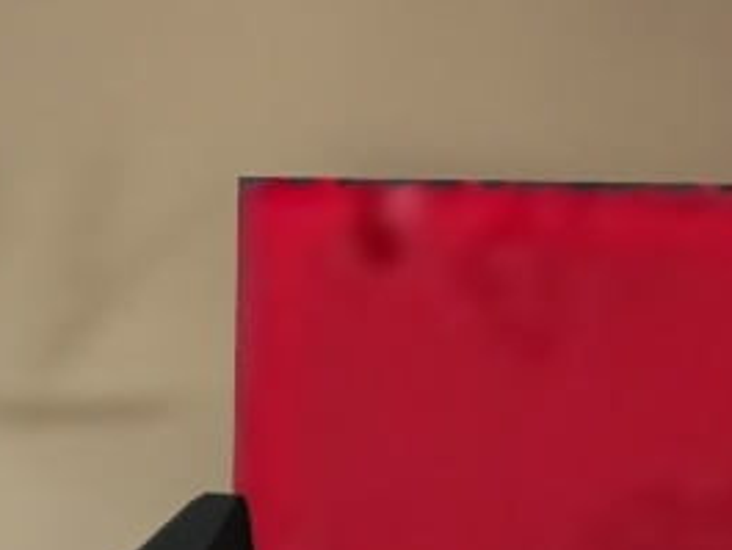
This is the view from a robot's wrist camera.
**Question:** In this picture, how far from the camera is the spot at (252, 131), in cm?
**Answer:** 15.5 cm

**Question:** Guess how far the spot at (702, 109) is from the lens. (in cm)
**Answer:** 15.3 cm

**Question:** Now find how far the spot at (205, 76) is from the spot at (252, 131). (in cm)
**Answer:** 0.6 cm

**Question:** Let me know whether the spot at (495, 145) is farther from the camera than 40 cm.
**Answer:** No

